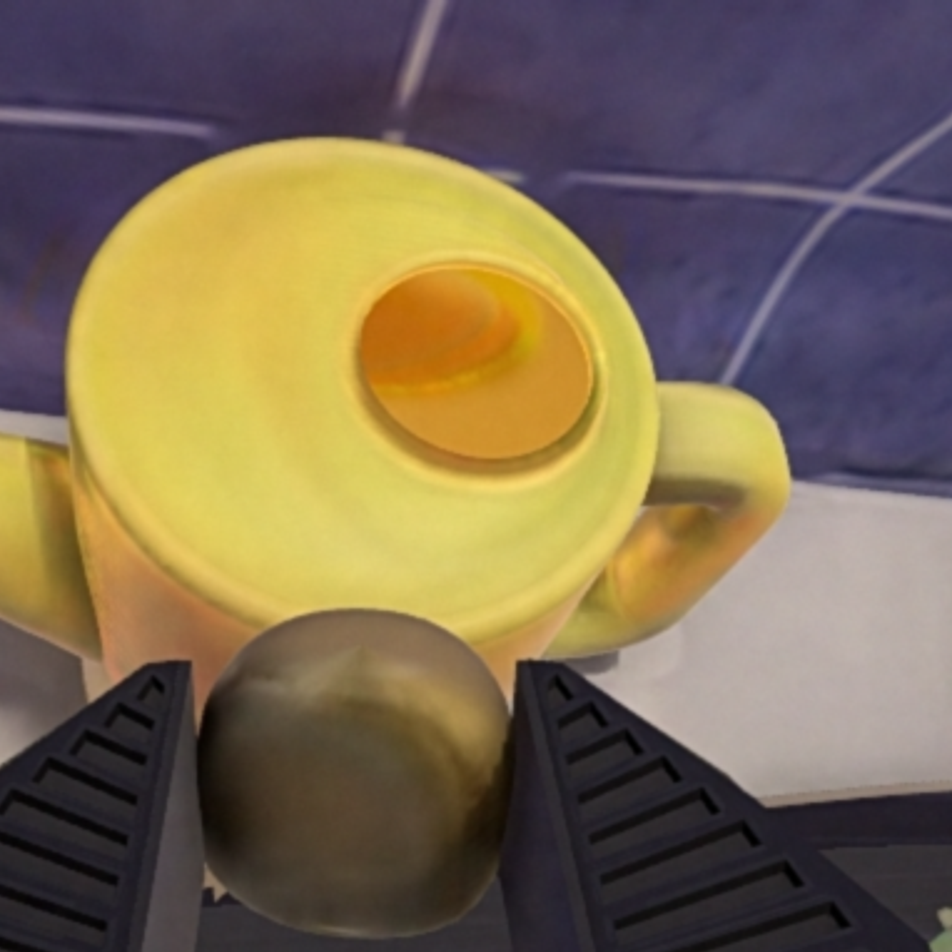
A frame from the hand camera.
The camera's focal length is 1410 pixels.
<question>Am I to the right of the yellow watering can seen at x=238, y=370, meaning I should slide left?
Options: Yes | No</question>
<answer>Yes</answer>
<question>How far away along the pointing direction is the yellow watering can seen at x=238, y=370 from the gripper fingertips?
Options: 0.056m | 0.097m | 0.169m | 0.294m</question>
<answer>0.097m</answer>
